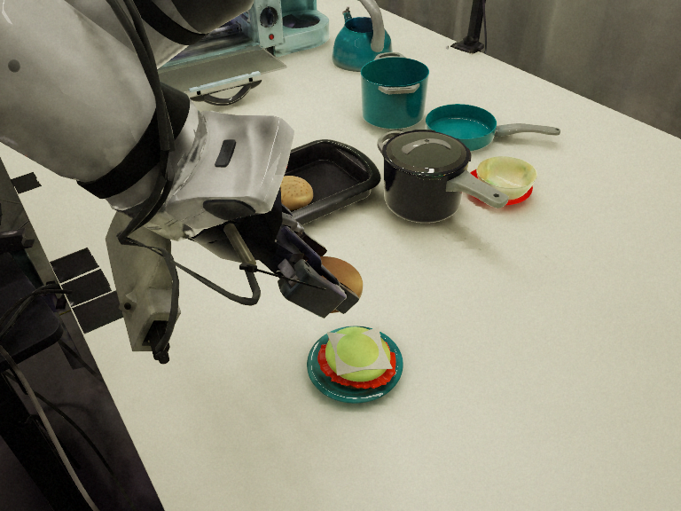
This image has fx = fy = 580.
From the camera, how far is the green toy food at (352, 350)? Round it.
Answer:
58cm or so.
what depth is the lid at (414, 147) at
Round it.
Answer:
75cm from the camera.
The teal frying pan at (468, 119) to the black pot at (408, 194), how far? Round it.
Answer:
I get 31cm.
